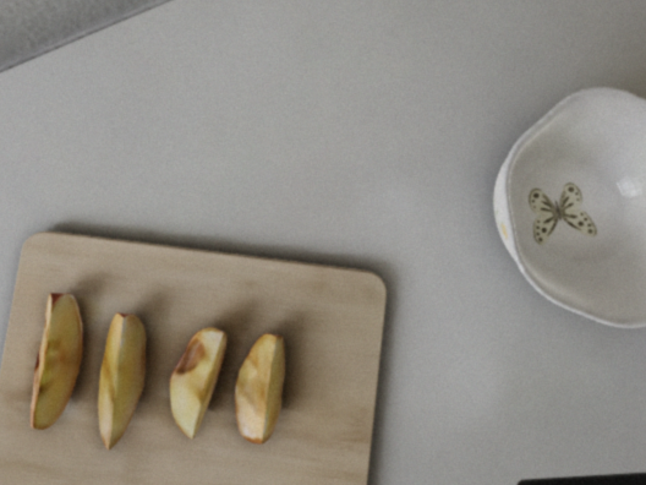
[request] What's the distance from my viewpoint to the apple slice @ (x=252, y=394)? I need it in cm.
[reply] 24.9 cm
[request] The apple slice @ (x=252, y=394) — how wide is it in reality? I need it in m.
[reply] 0.027 m
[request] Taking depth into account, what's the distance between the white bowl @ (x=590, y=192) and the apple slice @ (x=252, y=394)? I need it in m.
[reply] 0.242 m
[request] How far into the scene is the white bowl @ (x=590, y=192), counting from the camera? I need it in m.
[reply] 0.281 m
